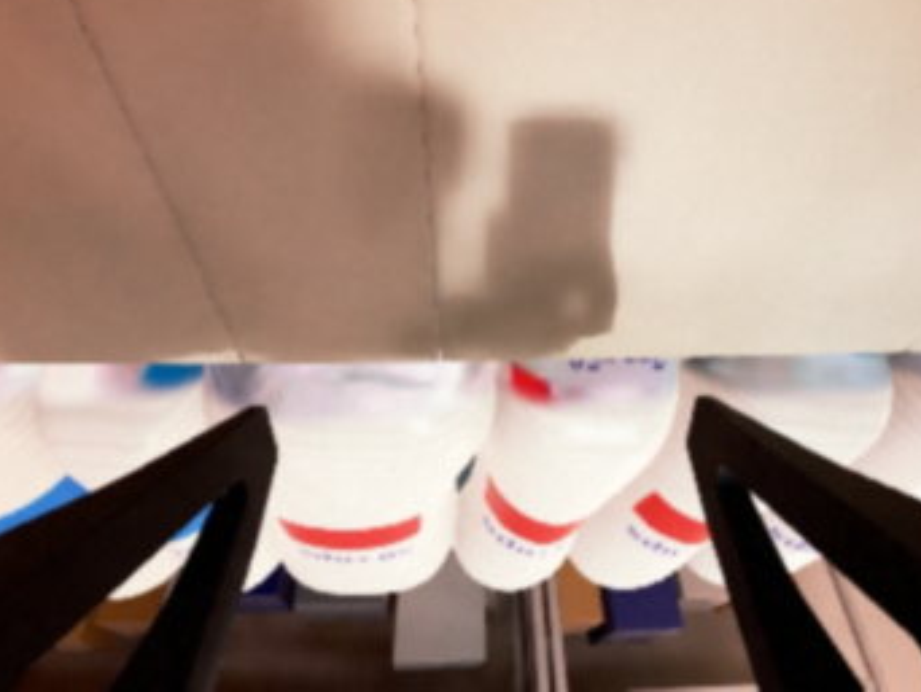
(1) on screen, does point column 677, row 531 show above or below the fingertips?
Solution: Point column 677, row 531 appears below the fingertips in the shot.
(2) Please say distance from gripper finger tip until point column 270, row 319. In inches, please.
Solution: Looks like 2.4 in.
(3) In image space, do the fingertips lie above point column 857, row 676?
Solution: Yes.
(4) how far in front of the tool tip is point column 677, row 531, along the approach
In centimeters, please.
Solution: 10.8 cm from the fingertips.
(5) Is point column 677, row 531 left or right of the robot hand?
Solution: Going by the photo, right.
